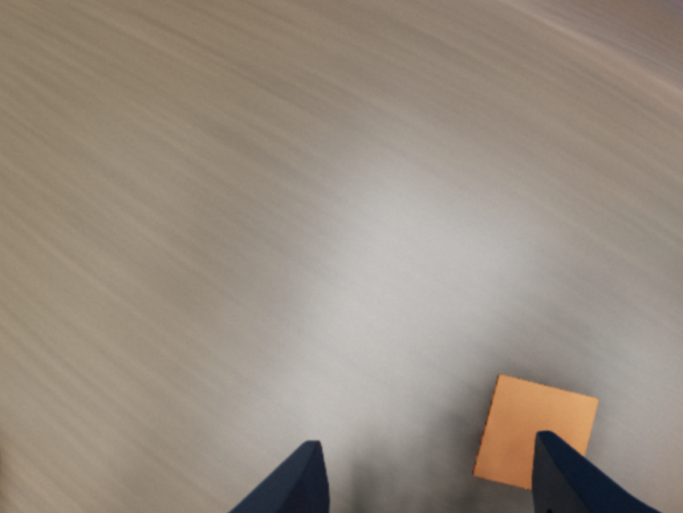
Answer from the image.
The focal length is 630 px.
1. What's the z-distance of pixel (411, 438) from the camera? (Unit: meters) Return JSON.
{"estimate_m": 0.150}
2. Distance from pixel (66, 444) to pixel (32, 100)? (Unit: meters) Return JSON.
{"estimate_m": 0.110}
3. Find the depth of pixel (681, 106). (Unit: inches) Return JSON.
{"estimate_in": 6.1}
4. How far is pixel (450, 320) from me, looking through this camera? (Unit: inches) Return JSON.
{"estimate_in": 6.1}
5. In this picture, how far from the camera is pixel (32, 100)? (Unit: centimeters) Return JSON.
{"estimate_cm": 18.9}
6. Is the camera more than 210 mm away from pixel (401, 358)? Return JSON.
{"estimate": false}
